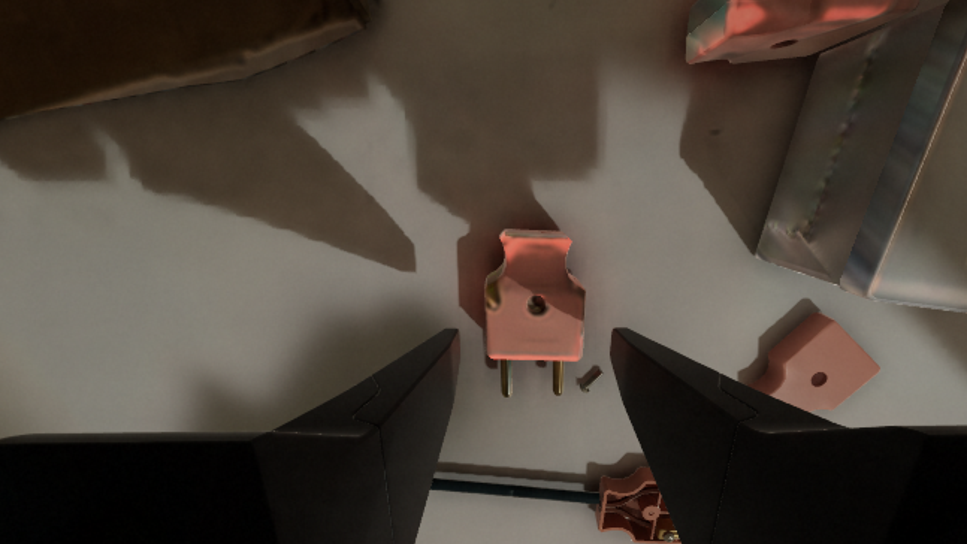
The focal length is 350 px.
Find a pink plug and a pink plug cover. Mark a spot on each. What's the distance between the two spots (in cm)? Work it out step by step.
Pink plug: at (519, 290), depth ≈ 11.2 cm
Pink plug cover: at (833, 360), depth ≈ 12.9 cm
Difference in the image plane ≈ 11.9 cm
Depth difference = 12.9 − 11.2 = 1.7 cm
Distance = √(difference in the image plane² + depth difference²) = √(11.9² + 1.7²) = 12.0 cm
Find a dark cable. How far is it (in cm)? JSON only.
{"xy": [540, 493], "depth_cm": 14.1}
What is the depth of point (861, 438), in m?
0.037
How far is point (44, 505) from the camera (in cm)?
3.2
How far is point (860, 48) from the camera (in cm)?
9.7
